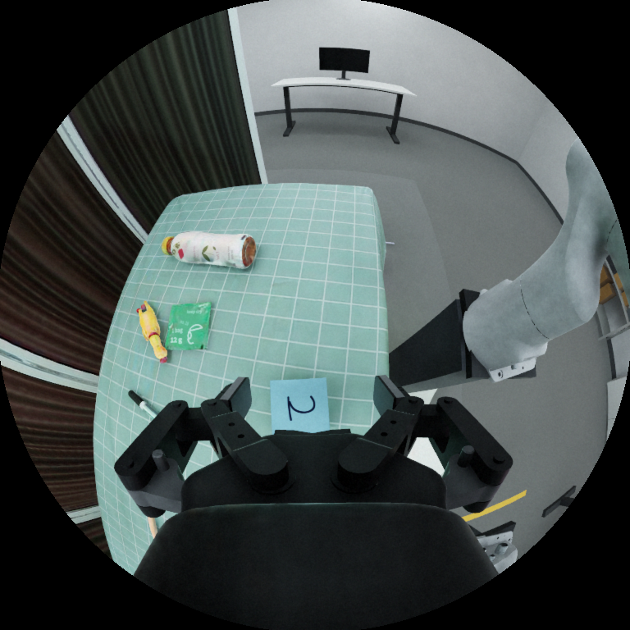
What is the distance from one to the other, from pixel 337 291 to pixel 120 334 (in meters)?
0.480

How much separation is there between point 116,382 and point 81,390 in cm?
24.3

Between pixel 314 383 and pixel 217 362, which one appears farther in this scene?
pixel 217 362

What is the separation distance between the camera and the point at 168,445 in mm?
64

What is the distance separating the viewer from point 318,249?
16.17 inches

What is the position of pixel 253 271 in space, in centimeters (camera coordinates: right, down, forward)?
(-11.5, -8.2, 39.5)

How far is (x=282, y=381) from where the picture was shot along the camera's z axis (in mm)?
255

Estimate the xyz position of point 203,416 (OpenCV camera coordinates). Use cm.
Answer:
(-5.4, 4.9, 9.0)

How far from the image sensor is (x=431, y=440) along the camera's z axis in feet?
0.295

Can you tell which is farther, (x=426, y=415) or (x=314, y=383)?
(x=314, y=383)

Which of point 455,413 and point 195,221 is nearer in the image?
point 455,413

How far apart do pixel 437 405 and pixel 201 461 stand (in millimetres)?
356

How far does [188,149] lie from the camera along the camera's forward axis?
0.533 meters

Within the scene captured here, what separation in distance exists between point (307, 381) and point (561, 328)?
1.122 ft

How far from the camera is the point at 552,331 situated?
0.533ft

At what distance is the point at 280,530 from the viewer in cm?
1.8

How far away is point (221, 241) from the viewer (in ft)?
1.135
